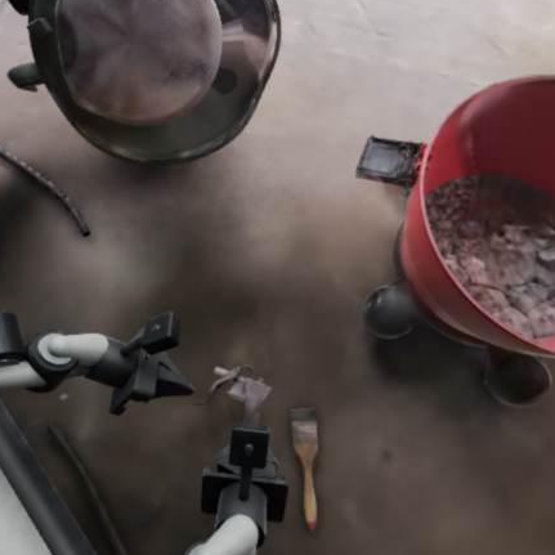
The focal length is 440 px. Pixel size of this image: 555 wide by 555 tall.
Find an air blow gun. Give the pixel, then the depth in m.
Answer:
[247,386], 0.635 m

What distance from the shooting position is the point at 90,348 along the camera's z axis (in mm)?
510

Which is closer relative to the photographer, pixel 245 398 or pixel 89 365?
pixel 89 365

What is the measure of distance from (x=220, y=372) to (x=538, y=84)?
568mm

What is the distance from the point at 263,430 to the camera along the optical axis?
0.488 metres

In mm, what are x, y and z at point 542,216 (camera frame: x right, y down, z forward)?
(404, -94, 689)

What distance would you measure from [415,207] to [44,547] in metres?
0.587

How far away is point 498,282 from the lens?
0.661m

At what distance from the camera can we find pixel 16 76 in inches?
24.61

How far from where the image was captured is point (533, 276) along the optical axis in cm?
66.8

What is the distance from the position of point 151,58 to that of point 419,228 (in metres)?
0.360

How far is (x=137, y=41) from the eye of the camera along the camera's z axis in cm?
45.9

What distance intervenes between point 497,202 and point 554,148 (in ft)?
0.336

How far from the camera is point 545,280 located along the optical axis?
0.658 metres

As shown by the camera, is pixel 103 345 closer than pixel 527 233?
Yes

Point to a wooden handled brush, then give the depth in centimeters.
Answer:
(301, 438), 66.2 centimeters

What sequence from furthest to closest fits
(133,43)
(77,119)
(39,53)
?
(77,119)
(39,53)
(133,43)

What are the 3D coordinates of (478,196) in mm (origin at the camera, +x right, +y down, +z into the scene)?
(315, -129, 704)

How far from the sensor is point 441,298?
1.779 feet
